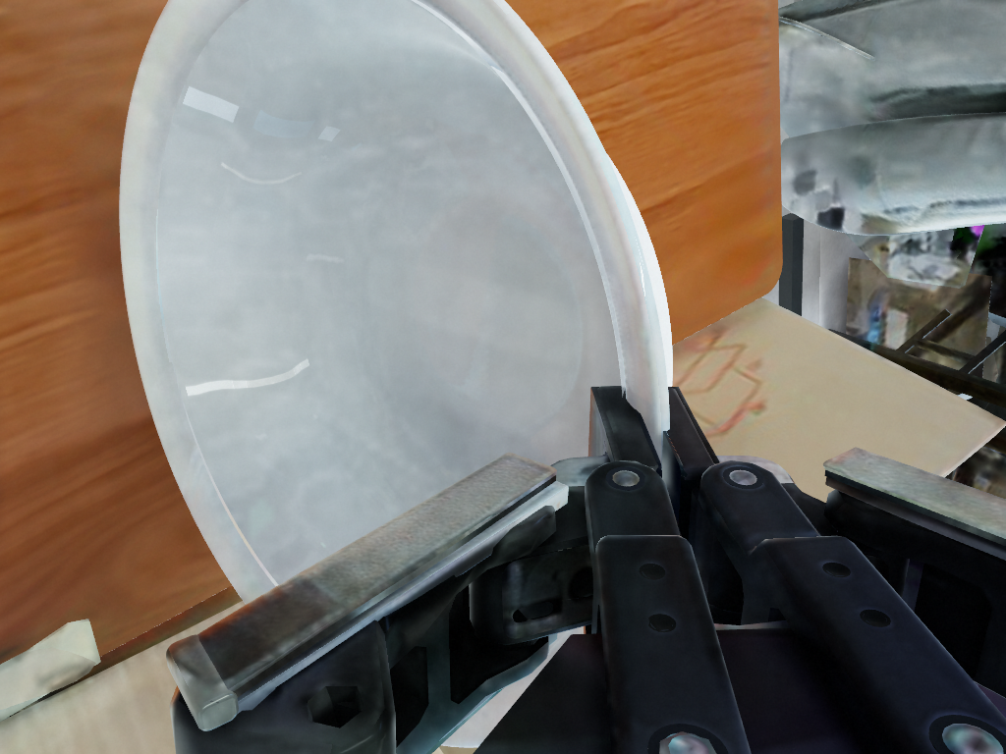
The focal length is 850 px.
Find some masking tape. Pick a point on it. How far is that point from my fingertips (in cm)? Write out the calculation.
Where the fingertips would meet: at (631, 428), depth ≈ 17.3 cm
Masking tape: at (36, 663), depth ≈ 36.3 cm
Forward = object depth − fingertip depth = 36.3 − 17.3 = 19.0 cm
Right of the fingertips ≈ -22.6 cm
Down from the fingertips ≈ 11.2 cm
Total distance = √(forward² + right² + down²) = √(19.0² + (-22.6)² + 11.2²) = 31.6 cm
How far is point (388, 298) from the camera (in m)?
0.292
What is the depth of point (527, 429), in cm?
26.4
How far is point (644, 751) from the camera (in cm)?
7.4
